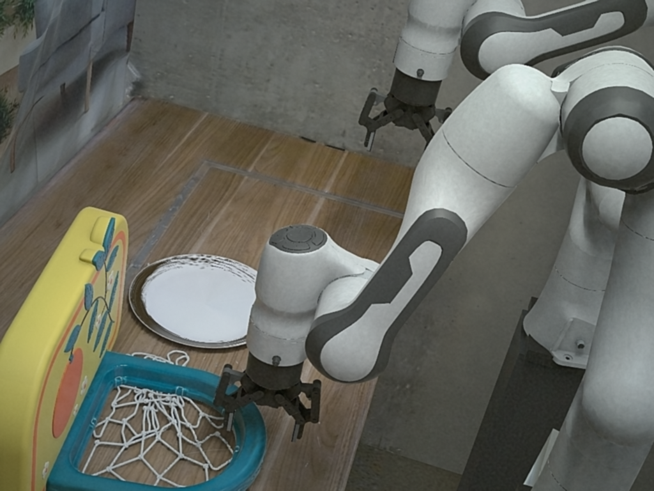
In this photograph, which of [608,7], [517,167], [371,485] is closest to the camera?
[517,167]

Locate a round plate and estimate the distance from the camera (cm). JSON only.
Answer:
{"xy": [195, 312], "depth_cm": 166.5}

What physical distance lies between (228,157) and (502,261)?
2.292 ft

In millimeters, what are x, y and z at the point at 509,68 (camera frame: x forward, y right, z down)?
(1045, 196, -191)

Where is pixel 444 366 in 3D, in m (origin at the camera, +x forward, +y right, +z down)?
(2.507, 0.303, 0.313)

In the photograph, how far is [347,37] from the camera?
212.9cm

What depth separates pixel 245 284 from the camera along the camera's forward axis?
1.755m

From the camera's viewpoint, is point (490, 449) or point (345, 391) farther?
point (490, 449)

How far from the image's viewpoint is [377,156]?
225.5 centimetres

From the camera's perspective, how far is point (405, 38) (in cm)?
146.8

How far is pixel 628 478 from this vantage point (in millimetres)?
1226

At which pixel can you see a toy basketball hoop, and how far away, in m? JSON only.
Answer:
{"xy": [68, 383], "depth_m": 1.261}

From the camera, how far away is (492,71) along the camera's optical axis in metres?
1.375

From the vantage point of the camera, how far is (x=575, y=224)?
1.652 meters

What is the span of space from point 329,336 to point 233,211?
87.5cm

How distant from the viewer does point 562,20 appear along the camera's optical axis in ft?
4.416

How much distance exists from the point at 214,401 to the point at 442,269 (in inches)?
16.71

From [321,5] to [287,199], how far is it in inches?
17.19

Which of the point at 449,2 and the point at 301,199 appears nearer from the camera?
the point at 449,2
